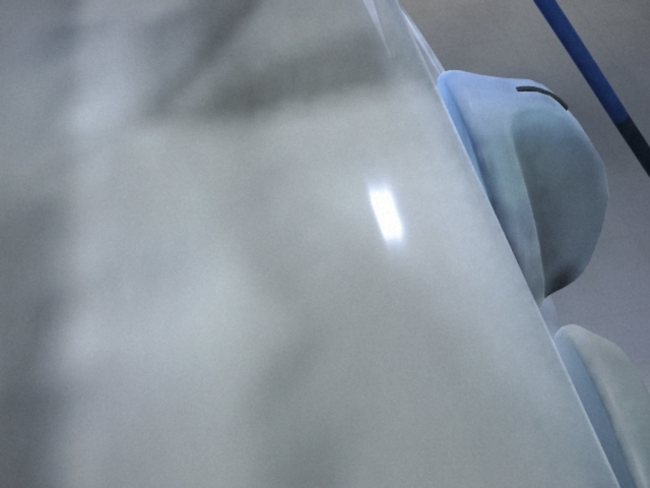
Tell me which of pixel (613, 177) and pixel (270, 251) sits nearer to the lens. pixel (270, 251)
Compute the depth of pixel (505, 433) in camera coordinates. (in cm) 9.9 cm
Can you measure pixel (505, 433) to pixel (108, 47)? (in cm) 9.7 cm
Give the depth of pixel (82, 193) relative to the camera. (in cm) 14.2 cm
Hey, which is nearer the camera, pixel (430, 128) or pixel (108, 47)? pixel (430, 128)
Give me the depth of pixel (216, 385). (in cm) 11.2 cm
Pixel (216, 385) is how far from pixel (82, 193)? (in cm) 4.1 cm
